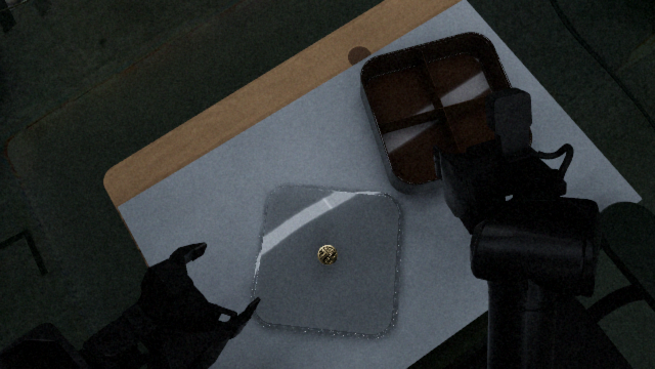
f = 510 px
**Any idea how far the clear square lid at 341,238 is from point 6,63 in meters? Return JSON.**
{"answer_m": 1.47}

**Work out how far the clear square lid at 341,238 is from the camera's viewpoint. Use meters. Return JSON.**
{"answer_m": 0.90}

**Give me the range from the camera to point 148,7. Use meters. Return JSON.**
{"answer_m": 1.77}

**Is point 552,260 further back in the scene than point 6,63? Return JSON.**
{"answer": false}

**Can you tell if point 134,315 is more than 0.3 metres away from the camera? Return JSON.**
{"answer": true}

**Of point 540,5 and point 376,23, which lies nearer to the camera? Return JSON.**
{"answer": "point 376,23"}

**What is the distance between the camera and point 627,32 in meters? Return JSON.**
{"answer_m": 1.68}

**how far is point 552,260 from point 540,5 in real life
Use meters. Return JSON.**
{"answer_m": 1.46}

